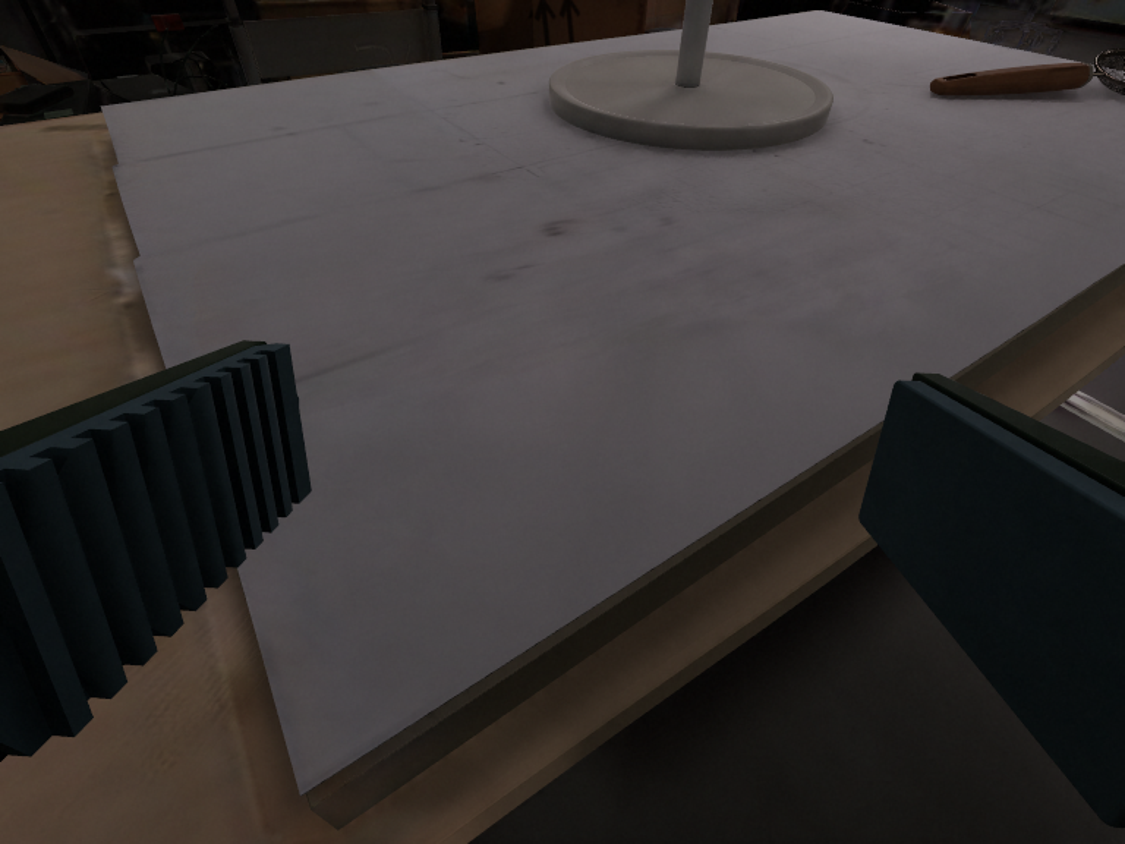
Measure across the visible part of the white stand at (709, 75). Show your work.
Physical size ≈ 20.4 cm
Endpoints: (550, 75), (811, 75)
Size in the image = 811 − 550 = 261 px
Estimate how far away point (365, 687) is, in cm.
12.2
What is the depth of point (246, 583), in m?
0.139
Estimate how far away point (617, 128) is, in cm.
36.3
